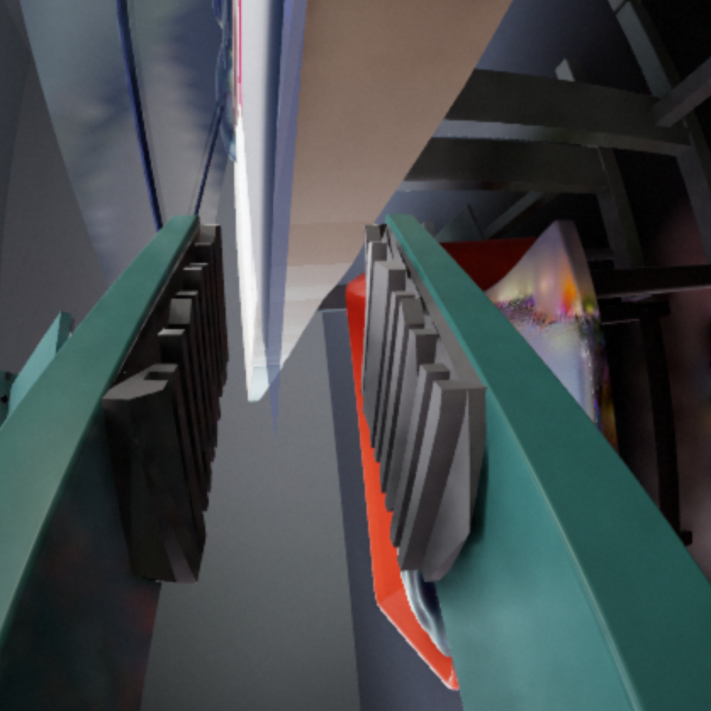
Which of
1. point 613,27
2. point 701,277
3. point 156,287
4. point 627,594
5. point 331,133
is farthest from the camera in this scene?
point 613,27

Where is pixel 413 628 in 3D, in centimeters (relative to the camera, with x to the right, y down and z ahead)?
(13.6, 60.2, 102.4)

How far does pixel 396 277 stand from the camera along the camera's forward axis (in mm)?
54

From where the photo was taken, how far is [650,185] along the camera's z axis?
852 mm

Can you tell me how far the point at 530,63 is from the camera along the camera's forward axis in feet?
3.758

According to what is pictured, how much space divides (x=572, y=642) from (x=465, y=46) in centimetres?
9.6

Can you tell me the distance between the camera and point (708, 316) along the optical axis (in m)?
0.764

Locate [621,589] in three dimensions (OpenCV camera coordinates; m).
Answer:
(0.014, 0.012, 0.022)

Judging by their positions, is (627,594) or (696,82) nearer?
(627,594)

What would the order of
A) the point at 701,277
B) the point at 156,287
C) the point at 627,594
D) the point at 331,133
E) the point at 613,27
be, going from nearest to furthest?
1. the point at 627,594
2. the point at 156,287
3. the point at 331,133
4. the point at 701,277
5. the point at 613,27

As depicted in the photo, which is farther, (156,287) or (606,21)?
(606,21)

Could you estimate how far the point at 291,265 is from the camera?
206 mm

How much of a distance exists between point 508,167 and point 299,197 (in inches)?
32.94

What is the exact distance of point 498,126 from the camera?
60.6cm

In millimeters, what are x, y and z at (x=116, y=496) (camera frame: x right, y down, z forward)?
(-18, 11, 35)

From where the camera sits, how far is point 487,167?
861 millimetres

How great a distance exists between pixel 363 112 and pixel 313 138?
1.5cm

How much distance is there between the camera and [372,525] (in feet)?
4.277

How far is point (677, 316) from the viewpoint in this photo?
0.839 meters

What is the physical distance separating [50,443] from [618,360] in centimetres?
116.1

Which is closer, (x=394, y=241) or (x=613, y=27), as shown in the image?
(x=394, y=241)

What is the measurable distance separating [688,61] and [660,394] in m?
0.589

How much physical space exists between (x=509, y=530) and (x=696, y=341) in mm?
981
